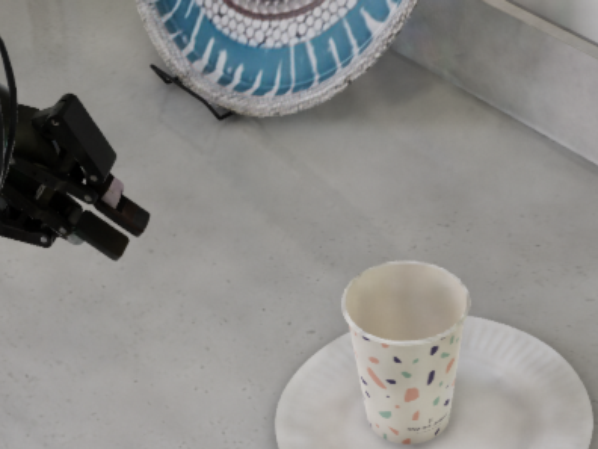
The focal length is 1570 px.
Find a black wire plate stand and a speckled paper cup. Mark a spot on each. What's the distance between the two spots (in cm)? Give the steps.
Black wire plate stand: pixel (153, 67), depth ≈ 149.4 cm
Speckled paper cup: pixel (413, 386), depth ≈ 108.6 cm
Offset in the image plane ≈ 34.9 cm
Depth offset = 149.4 - 108.6 = 40.8 cm
Total distance = √(offset in the image plane² + depth offset²) = √(34.9² + 40.8²) = 53.7 cm
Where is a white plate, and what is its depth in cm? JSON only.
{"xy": [506, 421], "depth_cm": 114.4}
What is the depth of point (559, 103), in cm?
138.3
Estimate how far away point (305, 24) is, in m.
1.417
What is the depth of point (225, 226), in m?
1.350
